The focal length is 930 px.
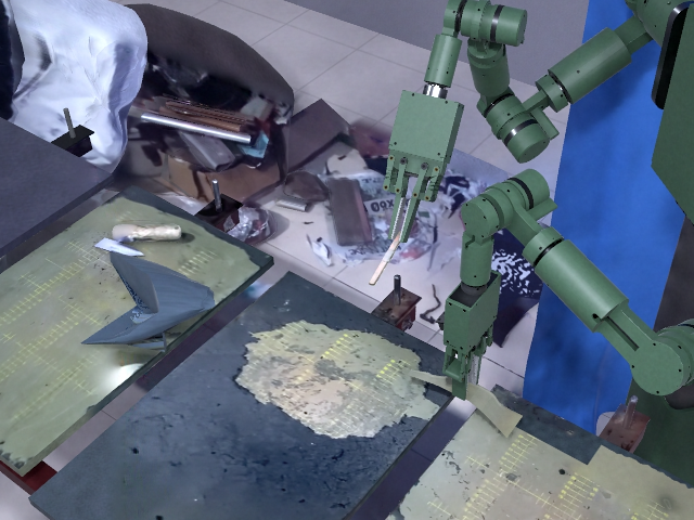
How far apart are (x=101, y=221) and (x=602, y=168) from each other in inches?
43.92

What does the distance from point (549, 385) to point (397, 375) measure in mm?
1078

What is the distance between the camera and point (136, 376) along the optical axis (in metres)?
1.625

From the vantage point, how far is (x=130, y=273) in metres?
1.731

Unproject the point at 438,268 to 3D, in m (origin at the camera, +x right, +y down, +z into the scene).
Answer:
(0.310, 0.028, 3.149)

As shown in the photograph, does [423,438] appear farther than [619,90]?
Yes

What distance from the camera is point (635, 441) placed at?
1511mm

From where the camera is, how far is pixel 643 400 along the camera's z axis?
5.587 feet

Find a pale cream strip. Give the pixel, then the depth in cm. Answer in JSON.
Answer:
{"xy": [489, 408], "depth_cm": 147.3}

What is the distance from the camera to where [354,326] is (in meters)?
1.685

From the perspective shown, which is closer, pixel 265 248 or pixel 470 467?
pixel 470 467

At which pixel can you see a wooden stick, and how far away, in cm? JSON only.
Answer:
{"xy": [374, 277], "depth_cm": 141.2}

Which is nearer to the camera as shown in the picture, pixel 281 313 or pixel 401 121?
pixel 401 121

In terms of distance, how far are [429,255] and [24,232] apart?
160.3cm

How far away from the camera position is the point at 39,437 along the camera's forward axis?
1.520 m

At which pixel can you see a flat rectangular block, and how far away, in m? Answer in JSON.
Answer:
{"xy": [352, 216], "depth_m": 3.326}

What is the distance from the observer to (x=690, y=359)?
1.141m

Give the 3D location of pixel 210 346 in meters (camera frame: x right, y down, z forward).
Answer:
(-0.243, 0.154, 1.659)

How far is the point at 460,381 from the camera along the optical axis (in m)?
1.399

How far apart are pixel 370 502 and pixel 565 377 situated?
623mm
